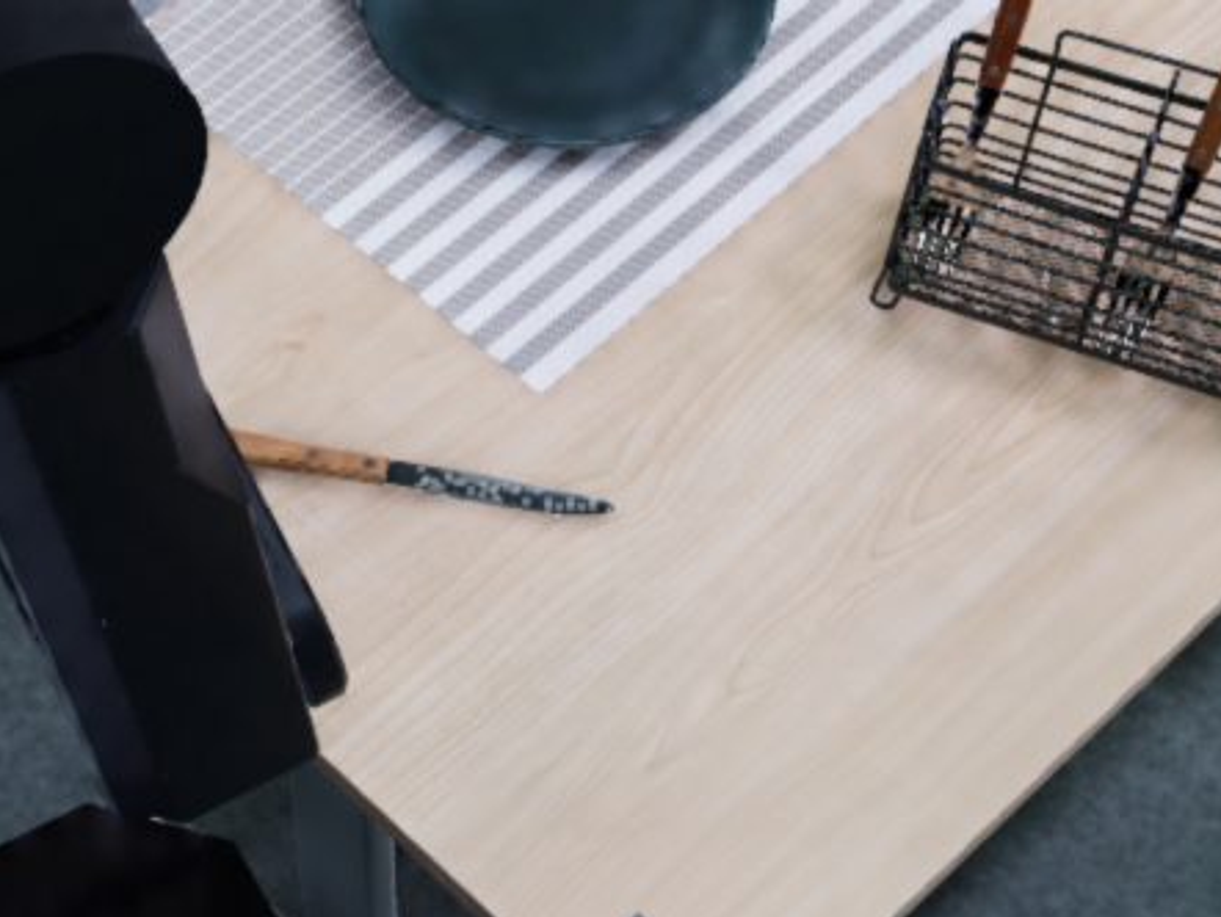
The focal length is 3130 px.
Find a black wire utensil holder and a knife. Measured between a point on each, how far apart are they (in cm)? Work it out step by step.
Black wire utensil holder: pixel (926, 142), depth ≈ 140.0 cm
Knife: pixel (313, 454), depth ≈ 145.3 cm
Gap in the image plane ≈ 30.9 cm
Depth gap = 145.3 - 140.0 = 5.3 cm
Total distance = √(gap in the image plane² + depth gap²) = √(30.9² + 5.3²) = 31.4 cm
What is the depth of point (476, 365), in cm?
149.1
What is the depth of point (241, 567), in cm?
113.0
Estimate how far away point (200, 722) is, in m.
1.202
